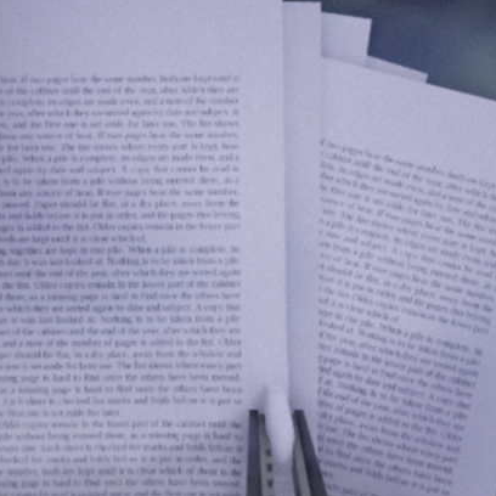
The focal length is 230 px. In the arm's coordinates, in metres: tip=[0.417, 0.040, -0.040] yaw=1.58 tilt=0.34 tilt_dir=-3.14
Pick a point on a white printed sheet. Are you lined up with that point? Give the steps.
White printed sheet: pixel (305, 266)
Going straight down, the gripper lands at: (274, 413)
Gap right in the image ≈ 0.014 m
Gap up in the image ≈ 0.063 m
Image right, in the arm's axes = (cos(yaw), sin(yaw)) = (cos(1.58), sin(1.58)) = (-0.009, 1.000)
Image up, in the arm's axes = (-sin(yaw), cos(yaw)) = (-1.000, -0.009)
Move = gap right × image right + gap up × image up = 0.014 × (-0.009, 1.000) + 0.063 × (-1.000, -0.009) = (-0.063, 0.013) m
Goal = tip + move = (0.417, 0.040) + (-0.063, 0.013) = (0.354, 0.053) m
Length of the move = √((-0.063)² + 0.013²) = 0.064 m
Lined up (within 0.02 m)? 0.064 ≥ 0.02, so no
